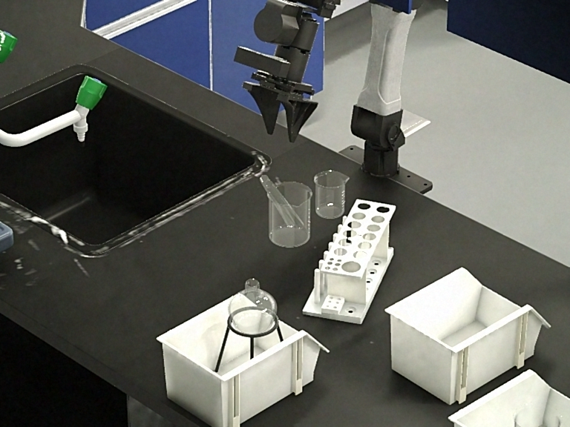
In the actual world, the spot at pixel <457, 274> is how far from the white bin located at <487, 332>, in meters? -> 0.16
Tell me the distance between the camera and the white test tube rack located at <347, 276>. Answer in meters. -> 3.46
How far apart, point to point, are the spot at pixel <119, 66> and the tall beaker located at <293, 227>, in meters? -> 0.73
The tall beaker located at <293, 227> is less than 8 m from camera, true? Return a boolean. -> True
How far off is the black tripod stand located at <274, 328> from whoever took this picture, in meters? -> 3.28
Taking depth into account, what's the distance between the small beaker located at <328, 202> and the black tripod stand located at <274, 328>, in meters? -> 0.52
